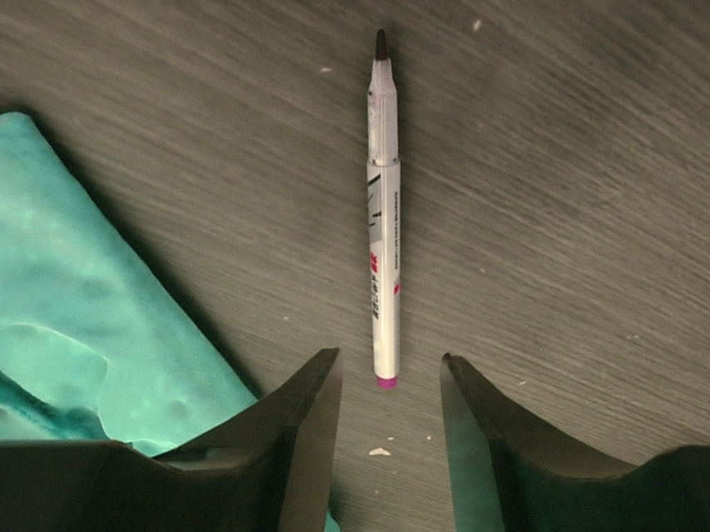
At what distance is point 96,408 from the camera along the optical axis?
0.217 metres

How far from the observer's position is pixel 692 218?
161 mm

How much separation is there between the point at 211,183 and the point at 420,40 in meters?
0.079

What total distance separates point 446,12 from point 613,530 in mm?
125

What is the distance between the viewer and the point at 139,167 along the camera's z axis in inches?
6.26

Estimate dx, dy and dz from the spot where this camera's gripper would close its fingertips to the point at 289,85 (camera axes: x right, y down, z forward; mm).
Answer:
(-29, -76, 2)

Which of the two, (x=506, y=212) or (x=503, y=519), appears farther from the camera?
(x=506, y=212)

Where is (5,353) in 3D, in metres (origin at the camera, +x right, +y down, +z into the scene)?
(-0.129, 0.033, 0.186)

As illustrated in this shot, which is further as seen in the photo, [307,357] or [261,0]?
[307,357]

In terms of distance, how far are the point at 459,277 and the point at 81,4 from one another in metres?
0.141

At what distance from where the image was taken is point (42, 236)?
0.158 metres

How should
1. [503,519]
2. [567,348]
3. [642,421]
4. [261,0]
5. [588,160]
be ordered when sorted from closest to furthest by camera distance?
[503,519], [261,0], [588,160], [567,348], [642,421]

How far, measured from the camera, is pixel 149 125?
151 mm

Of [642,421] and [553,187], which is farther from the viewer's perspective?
[642,421]

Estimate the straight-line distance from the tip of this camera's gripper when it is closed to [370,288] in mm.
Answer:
47

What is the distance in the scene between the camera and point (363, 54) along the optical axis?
0.445ft

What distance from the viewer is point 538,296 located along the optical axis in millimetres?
183

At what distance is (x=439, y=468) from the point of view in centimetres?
25.3

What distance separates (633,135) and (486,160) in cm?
4.4

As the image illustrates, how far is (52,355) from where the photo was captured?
19.2 cm

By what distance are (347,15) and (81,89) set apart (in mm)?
81

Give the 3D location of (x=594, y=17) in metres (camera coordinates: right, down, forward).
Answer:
(0.064, -0.066, 0.127)

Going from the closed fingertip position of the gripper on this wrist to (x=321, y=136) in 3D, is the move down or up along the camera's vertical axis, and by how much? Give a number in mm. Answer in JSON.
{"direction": "up", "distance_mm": 63}

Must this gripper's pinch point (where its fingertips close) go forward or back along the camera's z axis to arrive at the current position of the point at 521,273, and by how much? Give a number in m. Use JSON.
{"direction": "forward", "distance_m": 0.038}

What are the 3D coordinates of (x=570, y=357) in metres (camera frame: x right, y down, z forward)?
(0.091, 0.039, 0.202)

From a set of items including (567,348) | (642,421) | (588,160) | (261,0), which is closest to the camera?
(261,0)

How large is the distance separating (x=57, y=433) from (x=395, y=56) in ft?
0.670
